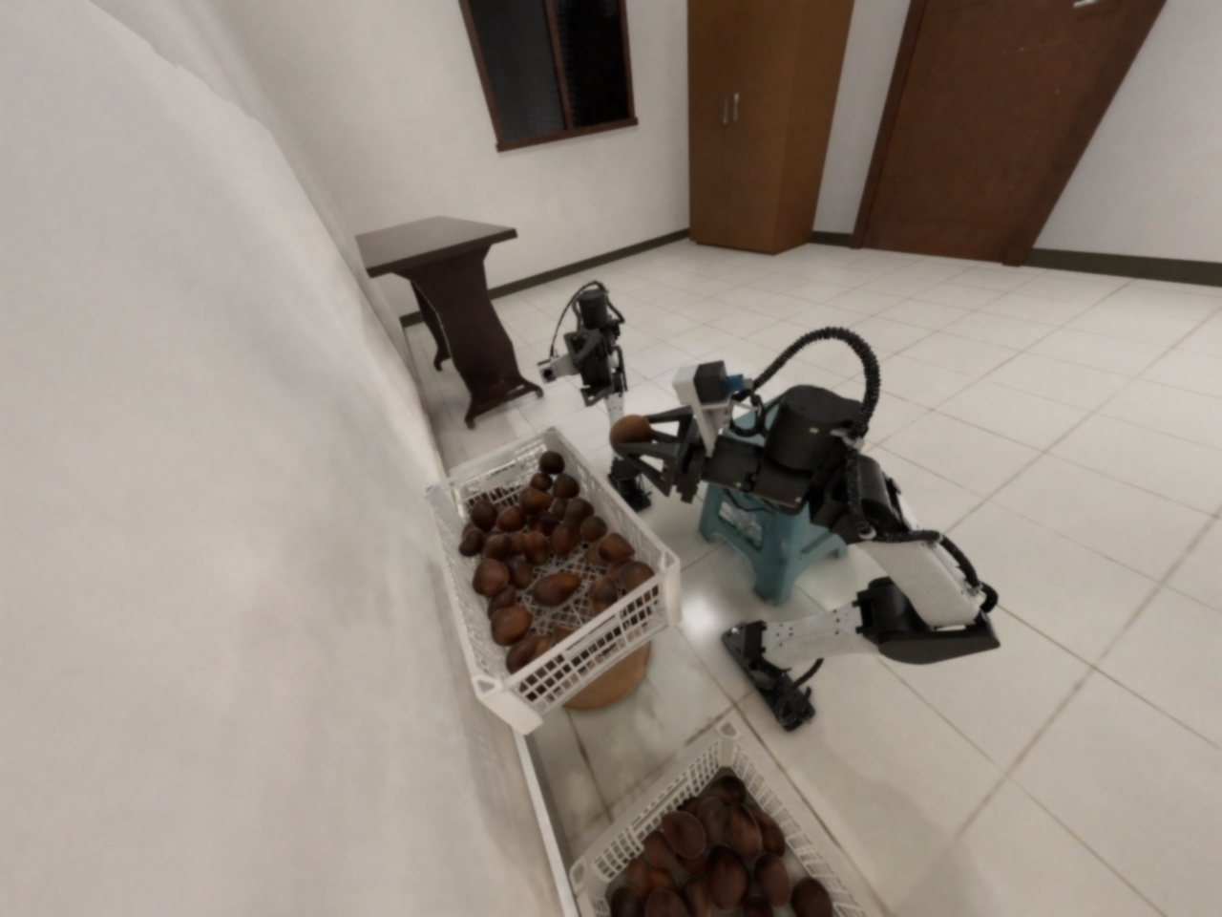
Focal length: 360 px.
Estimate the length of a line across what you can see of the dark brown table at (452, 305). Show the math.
Actual span ≈ 97.7 cm
Edges: (431, 217), (480, 415)
Span in the image = √((480 − 431)² + (415 − 217)²) = 204 px
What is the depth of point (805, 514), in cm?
71.4
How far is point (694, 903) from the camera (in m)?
0.511
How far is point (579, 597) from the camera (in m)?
0.591
